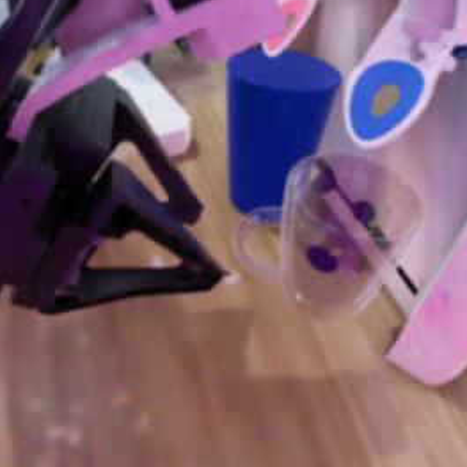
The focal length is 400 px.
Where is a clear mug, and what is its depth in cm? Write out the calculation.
Location: (338, 215)
Edges: (282, 286), (387, 167)
Size in pixels = √((387 - 282)² + (286 - 167)²) = 159 px
Actual size ≈ 9.4 cm
Depth = focal length × actual size / size in pixels = 400 × 9.4 / 159 = 23.6 cm
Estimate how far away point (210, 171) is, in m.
0.327
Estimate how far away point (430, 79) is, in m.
0.128
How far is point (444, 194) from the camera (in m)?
0.196
